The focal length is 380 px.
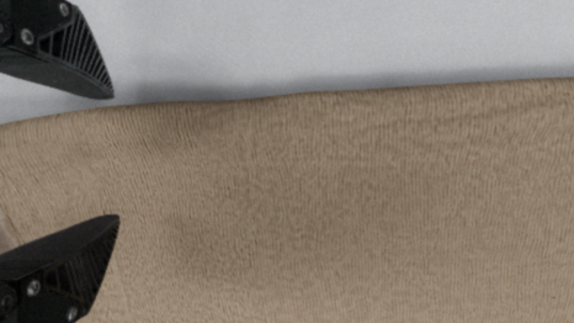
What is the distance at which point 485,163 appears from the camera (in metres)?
0.205

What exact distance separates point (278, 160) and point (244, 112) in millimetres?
33

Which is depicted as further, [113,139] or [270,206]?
[270,206]

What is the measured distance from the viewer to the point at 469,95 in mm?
189

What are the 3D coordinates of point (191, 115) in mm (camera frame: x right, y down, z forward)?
(-50, -24, 192)

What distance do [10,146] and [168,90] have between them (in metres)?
0.087

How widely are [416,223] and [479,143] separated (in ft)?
0.183

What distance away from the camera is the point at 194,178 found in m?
0.213

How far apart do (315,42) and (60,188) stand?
0.536 ft

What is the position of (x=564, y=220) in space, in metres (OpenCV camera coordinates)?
(0.152, 0.031, 0.217)

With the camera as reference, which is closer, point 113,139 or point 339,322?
point 113,139

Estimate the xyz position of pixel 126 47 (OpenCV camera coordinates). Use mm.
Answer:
(-86, -61, 194)

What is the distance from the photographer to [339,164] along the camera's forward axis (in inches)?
8.08

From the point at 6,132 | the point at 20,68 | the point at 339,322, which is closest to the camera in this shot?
the point at 20,68

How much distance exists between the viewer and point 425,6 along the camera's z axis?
18.5 centimetres

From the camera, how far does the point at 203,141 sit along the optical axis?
19.8 centimetres

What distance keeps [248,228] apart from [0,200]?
0.457 ft

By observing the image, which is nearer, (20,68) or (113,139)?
(20,68)

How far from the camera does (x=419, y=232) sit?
222mm

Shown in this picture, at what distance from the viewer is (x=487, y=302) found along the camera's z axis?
0.240 metres

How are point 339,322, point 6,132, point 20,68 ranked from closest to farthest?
point 20,68
point 6,132
point 339,322

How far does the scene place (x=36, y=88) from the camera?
203 millimetres

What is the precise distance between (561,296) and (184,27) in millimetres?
266
